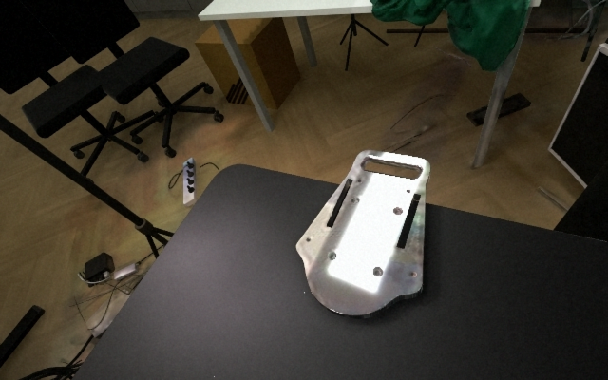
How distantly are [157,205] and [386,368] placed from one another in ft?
5.47

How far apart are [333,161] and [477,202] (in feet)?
2.22

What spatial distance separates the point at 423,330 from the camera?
38.2 cm

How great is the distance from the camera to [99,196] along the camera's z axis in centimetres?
81.0

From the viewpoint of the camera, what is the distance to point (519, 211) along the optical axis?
1.19 meters

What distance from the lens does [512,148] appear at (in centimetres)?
135.1

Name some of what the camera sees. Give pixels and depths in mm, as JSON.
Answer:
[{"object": "flat metal plate", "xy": [358, 238], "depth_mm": 456}]

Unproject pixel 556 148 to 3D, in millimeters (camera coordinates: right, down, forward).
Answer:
(975, -160, 1180)

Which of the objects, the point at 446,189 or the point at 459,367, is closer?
the point at 459,367

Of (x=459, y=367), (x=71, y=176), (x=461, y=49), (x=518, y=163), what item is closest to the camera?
(x=459, y=367)

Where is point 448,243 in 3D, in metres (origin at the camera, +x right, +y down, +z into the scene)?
(0.207, 0.077, 0.436)

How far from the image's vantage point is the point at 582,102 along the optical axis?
1.00m

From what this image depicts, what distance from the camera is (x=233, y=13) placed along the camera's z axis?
3.947ft

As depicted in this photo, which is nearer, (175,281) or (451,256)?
(451,256)

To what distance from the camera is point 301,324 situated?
0.42 meters

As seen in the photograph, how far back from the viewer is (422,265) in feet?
1.34

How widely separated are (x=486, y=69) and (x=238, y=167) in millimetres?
815

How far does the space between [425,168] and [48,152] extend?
0.80m
